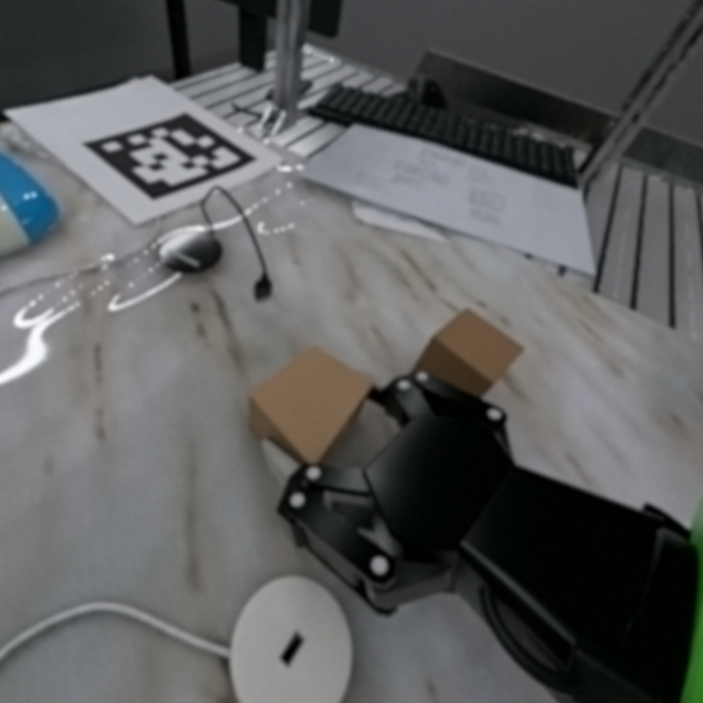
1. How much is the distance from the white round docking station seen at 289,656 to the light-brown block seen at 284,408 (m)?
0.120
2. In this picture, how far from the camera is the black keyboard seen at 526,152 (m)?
0.626
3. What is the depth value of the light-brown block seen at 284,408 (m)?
0.245
